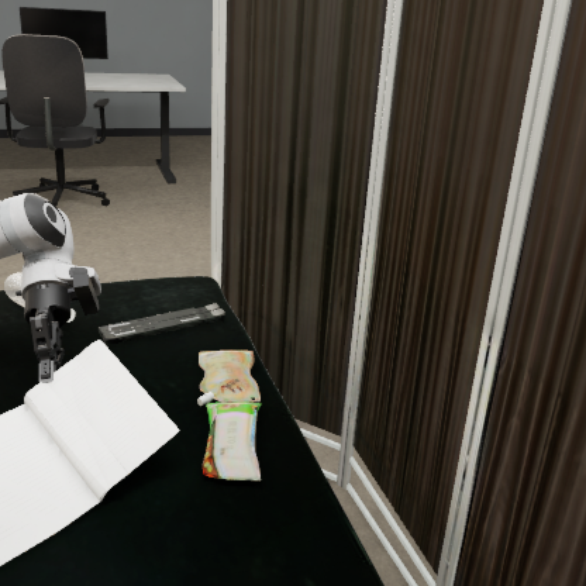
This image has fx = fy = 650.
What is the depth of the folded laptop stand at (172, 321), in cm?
144.4
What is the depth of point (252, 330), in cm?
205.9
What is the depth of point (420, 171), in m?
1.509
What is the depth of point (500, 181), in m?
1.253
